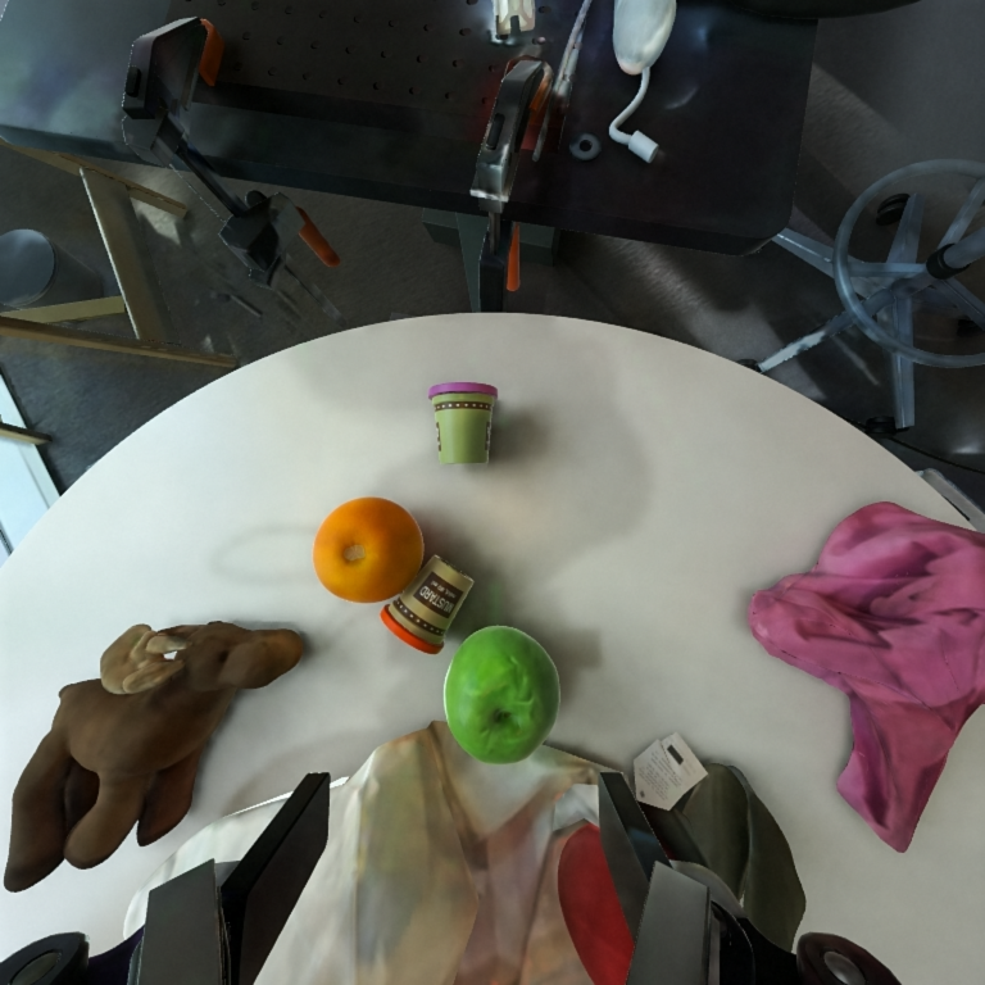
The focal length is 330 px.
Prompt: What's the actual width across the orange @ (348, 559) (cm)? Answer in JSON.
Response: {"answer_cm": 7.2}

Prompt: For a two-finger grasp, how wide is the green container @ (464, 423) (cm)? Answer in JSON.
Response: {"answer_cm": 3.9}

Prompt: How wide must the gripper open to fit around the green toy fruit (cm)? Answer in JSON.
Response: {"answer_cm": 7.3}

Prompt: How far is the green toy fruit @ (518, 679) away from the orange @ (348, 559) (cm)? Answer in JSON.
Response: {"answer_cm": 12.8}

